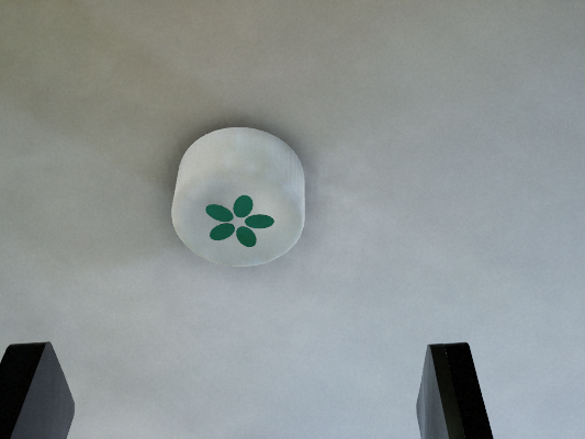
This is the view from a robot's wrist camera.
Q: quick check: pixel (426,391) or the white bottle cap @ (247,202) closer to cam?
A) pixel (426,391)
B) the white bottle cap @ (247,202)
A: A)
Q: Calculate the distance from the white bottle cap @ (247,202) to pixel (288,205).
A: 0.009 meters
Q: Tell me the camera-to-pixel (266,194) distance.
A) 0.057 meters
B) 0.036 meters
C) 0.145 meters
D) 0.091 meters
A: C)
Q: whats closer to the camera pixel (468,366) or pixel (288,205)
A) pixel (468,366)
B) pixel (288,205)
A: A)
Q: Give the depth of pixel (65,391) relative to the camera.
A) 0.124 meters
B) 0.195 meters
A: A)
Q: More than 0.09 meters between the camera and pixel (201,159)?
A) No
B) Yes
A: B)
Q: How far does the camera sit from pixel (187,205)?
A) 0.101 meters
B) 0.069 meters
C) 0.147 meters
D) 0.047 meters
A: C)
